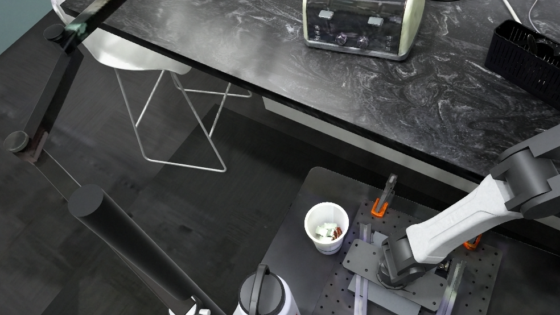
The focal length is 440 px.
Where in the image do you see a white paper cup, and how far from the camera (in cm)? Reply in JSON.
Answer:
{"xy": [332, 212], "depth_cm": 94.4}

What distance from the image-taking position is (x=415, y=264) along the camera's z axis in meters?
0.75

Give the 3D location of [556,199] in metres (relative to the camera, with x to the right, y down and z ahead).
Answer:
(0.353, 0.053, 0.562)

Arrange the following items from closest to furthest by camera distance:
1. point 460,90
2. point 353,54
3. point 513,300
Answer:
point 513,300 < point 460,90 < point 353,54

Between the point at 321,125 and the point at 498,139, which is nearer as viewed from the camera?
the point at 498,139

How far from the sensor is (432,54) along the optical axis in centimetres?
112.8

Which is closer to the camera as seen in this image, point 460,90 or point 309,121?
point 460,90

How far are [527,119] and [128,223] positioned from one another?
3.041ft

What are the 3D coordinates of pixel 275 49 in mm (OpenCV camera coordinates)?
(-12, -299, 1217)

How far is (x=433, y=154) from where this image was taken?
38.27 inches

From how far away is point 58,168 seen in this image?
27.43 inches

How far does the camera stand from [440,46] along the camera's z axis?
1138mm

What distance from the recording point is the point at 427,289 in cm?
86.2

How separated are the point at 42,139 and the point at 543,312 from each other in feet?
3.19

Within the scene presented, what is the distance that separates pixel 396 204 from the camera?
101.6 cm

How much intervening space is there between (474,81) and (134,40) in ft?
3.24

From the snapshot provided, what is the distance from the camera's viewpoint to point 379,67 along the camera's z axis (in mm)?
1128

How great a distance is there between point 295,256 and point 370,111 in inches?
15.28
